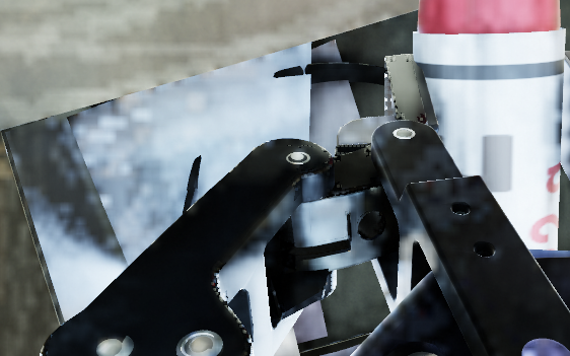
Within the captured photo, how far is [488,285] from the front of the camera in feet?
0.270

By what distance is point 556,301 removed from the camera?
79 mm

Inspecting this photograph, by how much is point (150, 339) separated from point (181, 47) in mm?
250

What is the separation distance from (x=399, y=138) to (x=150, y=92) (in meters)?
0.322

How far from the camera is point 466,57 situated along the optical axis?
144 mm

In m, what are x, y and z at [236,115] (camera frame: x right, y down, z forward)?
(-0.028, -0.038, 0.439)

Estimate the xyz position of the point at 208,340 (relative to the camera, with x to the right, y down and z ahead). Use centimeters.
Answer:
(-0.8, 1.8, 8.2)

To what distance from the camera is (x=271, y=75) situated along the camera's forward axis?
0.440 meters

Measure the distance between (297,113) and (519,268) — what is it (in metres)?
0.366

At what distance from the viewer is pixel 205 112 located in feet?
1.425

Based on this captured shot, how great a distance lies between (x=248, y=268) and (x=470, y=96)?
6.7 centimetres

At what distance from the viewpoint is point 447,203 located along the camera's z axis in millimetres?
97

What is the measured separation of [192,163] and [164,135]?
23 millimetres

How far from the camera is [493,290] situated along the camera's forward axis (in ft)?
0.267

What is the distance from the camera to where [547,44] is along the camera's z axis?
14.3cm

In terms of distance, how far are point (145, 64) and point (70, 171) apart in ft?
0.351

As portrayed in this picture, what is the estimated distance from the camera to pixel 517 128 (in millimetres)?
145

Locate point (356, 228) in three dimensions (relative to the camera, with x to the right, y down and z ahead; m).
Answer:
(0.012, 0.009, 0.123)
